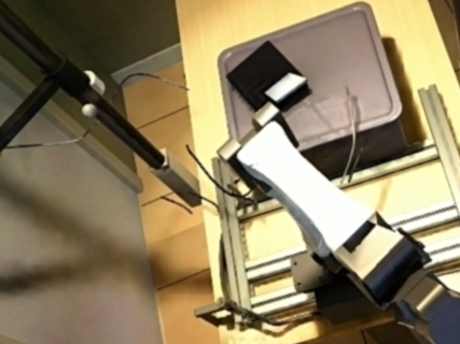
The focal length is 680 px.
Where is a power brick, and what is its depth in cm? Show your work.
Location: (274, 86)
Edge pixels: (247, 56), (287, 104)
Span in pixels = sqrt((287 - 247)^2 + (104 - 56)^2) = 62 px
True span: about 13.1 cm
Depth = focal length * true span / span in pixels = 680 * 13.1 / 62 = 143.7 cm
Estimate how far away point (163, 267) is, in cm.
243.6
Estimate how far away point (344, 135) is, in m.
1.284
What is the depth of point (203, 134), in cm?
162.8
